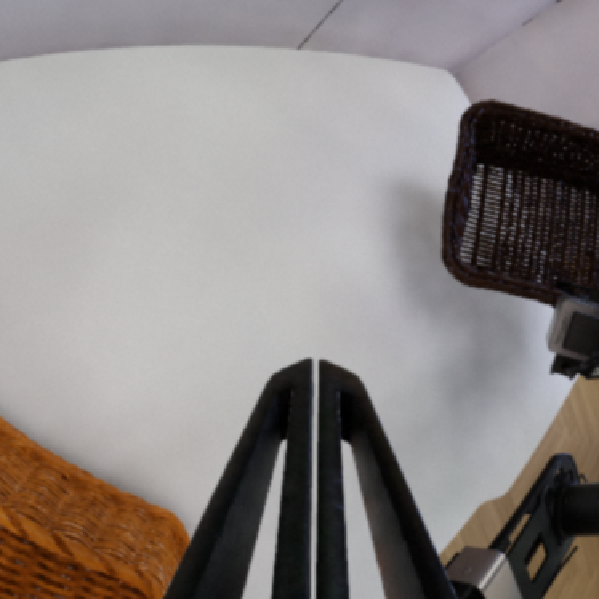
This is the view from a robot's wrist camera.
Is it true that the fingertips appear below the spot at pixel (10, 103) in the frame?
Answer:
Yes
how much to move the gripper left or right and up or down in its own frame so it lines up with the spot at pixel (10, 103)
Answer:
Left: 24.7 centimeters, up: 6.4 centimeters
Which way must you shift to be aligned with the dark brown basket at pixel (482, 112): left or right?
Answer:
Right
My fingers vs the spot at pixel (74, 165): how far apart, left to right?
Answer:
Left: 18.7 centimeters
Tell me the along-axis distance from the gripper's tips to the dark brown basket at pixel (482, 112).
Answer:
36.6 centimeters
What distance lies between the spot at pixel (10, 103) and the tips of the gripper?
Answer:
34.9 centimeters
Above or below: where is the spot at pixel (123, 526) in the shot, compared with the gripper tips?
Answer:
Below
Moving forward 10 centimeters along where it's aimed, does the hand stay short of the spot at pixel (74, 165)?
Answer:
Yes
